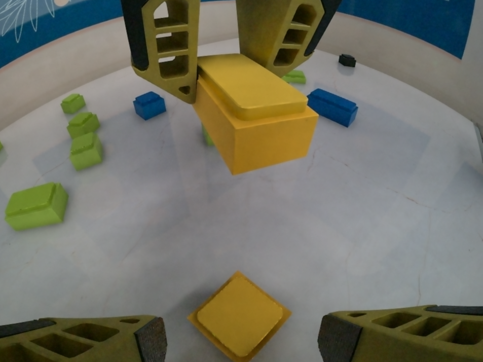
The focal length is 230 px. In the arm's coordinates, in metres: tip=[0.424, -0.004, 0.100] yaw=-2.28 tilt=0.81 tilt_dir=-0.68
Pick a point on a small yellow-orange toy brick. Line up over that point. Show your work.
Small yellow-orange toy brick: pixel (225, 312)
Going straight down, the gripper lands at: (241, 339)
Gap right in the image ≈ -0.006 m
Gap up in the image ≈ 0.011 m
Image right, in the arm's axes = (cos(yaw), sin(yaw)) = (cos(-2.28), sin(-2.28)) = (-0.651, -0.759)
Image up, in the arm's axes = (-sin(yaw), cos(yaw)) = (0.759, -0.651)
Move = gap right × image right + gap up × image up = -0.006 × (-0.651, -0.759) + 0.011 × (0.759, -0.651) = (0.012, -0.003) m
Target = tip + move = (0.424, -0.004) + (0.012, -0.003) = (0.436, -0.007) m
Distance to move = √(0.012² + (-0.003)²) = 0.012 m
Lined up to begin with (within 0.02 m)? 0.012 < 0.02, so yes
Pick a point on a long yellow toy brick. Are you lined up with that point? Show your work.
Long yellow toy brick: pixel (272, 127)
Going straight down, the gripper lands at: (241, 339)
Gap right in the image ≈ 0.011 m
Gap up in the image ≈ 0.052 m
Image right, in the arm's axes = (cos(yaw), sin(yaw)) = (cos(-2.28), sin(-2.28)) = (-0.651, -0.759)
Image up, in the arm's axes = (-sin(yaw), cos(yaw)) = (0.759, -0.651)
Move = gap right × image right + gap up × image up = 0.011 × (-0.651, -0.759) + 0.052 × (0.759, -0.651) = (0.032, -0.042) m
Target = tip + move = (0.424, -0.004) + (0.032, -0.042) = (0.456, -0.046) m
Distance to move = √(0.032² + (-0.042)²) = 0.053 m
Lined up (within 0.02 m)? 0.053 ≥ 0.02, so no
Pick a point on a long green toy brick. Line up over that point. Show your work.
Long green toy brick: pixel (31, 209)
Going straight down, the gripper lands at: (241, 339)
Gap right in the image ≈ -0.171 m
Gap up in the image ≈ 0.078 m
Image right, in the arm's axes = (cos(yaw), sin(yaw)) = (cos(-2.28), sin(-2.28)) = (-0.651, -0.759)
Image up, in the arm's axes = (-sin(yaw), cos(yaw)) = (0.759, -0.651)
Move = gap right × image right + gap up × image up = -0.171 × (-0.651, -0.759) + 0.078 × (0.759, -0.651) = (0.171, 0.079) m
Target = tip + move = (0.424, -0.004) + (0.171, 0.079) = (0.595, 0.075) m
Distance to move = √(0.171² + 0.079²) = 0.188 m
Lined up to begin with (within 0.02 m)? 0.188 ≥ 0.02, so no
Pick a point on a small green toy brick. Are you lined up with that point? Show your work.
Small green toy brick: pixel (81, 156)
Going straight down, the gripper lands at: (241, 339)
Gap right in the image ≈ -0.152 m
Gap up in the image ≈ 0.152 m
Image right, in the arm's axes = (cos(yaw), sin(yaw)) = (cos(-2.28), sin(-2.28)) = (-0.651, -0.759)
Image up, in the arm's axes = (-sin(yaw), cos(yaw)) = (0.759, -0.651)
Move = gap right × image right + gap up × image up = -0.152 × (-0.651, -0.759) + 0.152 × (0.759, -0.651) = (0.214, 0.016) m
Target = tip + move = (0.424, -0.004) + (0.214, 0.016) = (0.638, 0.012) m
Distance to move = √(0.214² + 0.016²) = 0.215 m
Lined up (within 0.02 m)? 0.215 ≥ 0.02, so no
